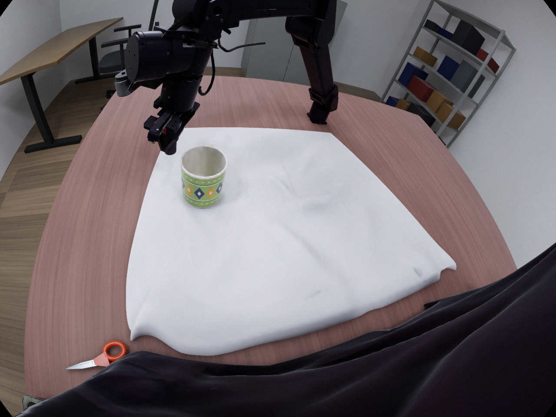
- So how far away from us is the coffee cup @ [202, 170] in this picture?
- Close to 43.3 cm.
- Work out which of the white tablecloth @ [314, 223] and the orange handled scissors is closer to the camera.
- The orange handled scissors are closer.
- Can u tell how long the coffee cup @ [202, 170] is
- It's about 11.2 cm long.
